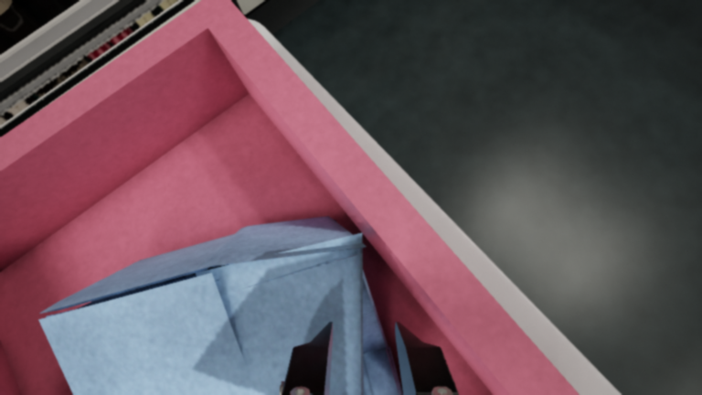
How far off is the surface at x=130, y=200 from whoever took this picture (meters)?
Roughly 0.325m from the viewpoint.

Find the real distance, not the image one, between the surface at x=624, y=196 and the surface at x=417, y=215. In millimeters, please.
roughly 999mm

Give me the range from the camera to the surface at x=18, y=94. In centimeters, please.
Roughly 96.2cm.

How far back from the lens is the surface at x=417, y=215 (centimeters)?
The depth is 21.6cm.

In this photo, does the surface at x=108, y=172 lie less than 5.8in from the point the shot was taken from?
no

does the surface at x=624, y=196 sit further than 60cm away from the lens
yes

